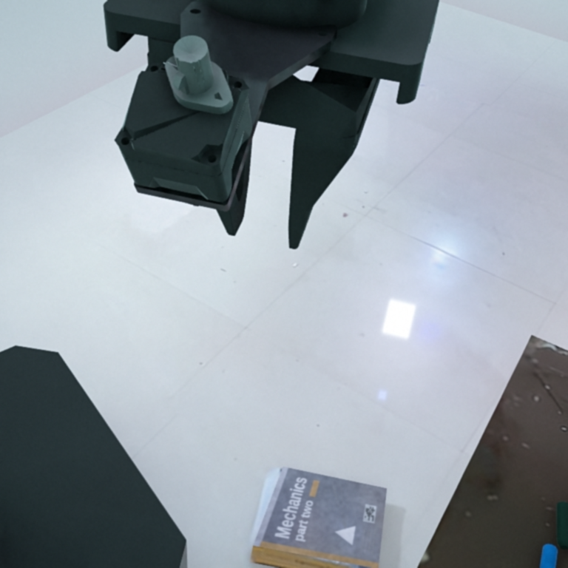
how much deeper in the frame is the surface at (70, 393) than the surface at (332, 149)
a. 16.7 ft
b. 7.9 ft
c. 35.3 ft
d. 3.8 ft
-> d. 3.8 ft
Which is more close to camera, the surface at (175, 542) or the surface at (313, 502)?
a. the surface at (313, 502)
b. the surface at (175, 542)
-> b. the surface at (175, 542)
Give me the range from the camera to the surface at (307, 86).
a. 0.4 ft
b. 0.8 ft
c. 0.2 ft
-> b. 0.8 ft
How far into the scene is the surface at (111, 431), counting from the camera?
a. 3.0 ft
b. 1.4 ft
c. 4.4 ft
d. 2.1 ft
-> c. 4.4 ft
